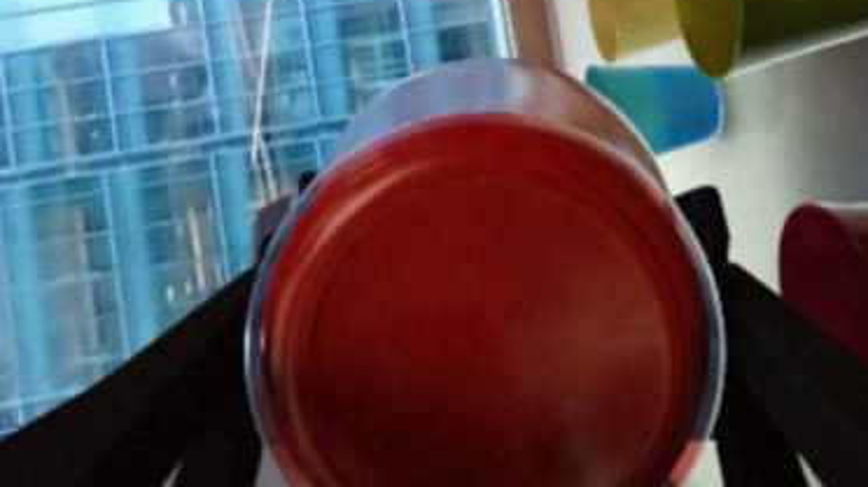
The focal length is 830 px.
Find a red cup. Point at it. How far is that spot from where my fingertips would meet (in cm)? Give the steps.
Where the fingertips would meet: at (488, 300), depth ≈ 11.6 cm
Red cup: at (572, 380), depth ≈ 9.0 cm
Ahead = object depth − fingertip depth = 9.0 − 11.6 = -2.6 cm
Right of the fingertips ≈ 0.9 cm
Down from the fingertips ≈ 0.3 cm
Straight-line distance = √(ahead² + right² + down²) = √((-2.6)² + 0.9² + 0.3²) = 2.8 cm
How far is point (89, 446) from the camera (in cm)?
7.0
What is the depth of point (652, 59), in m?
0.716
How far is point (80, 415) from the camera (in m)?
0.074
